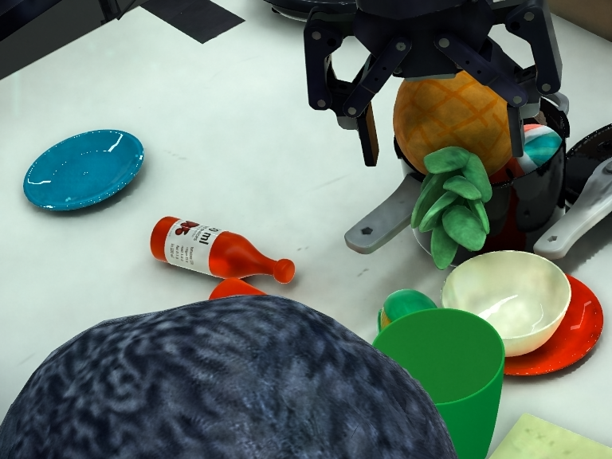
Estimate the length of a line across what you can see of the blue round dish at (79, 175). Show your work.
Actual size: about 9.9 cm
Opposite edges: (24, 189), (144, 149)
Apparent size = sqrt((144 - 24)^2 + (189 - 149)^2) = 126 px
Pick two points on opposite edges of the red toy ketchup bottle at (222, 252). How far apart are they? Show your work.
Actual size: about 3.2 cm
Opposite edges: (216, 276), (228, 232)
Apparent size = sqrt((228 - 216)^2 + (276 - 232)^2) = 46 px
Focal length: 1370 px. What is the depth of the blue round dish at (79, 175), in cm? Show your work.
Depth = focal length * actual size / apparent size = 1370 * 9.9 / 126 = 107.6 cm
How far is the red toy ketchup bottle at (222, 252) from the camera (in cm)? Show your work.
Depth = focal length * actual size / apparent size = 1370 * 3.2 / 46 = 95.3 cm
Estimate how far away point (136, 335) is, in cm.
67.8
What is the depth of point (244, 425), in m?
0.623
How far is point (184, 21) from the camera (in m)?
1.261
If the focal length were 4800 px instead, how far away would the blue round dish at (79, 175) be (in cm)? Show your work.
Depth = focal length * actual size / apparent size = 4800 * 9.9 / 126 = 377.1 cm
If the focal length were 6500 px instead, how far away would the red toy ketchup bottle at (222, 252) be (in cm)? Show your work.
Depth = focal length * actual size / apparent size = 6500 * 3.2 / 46 = 452.2 cm
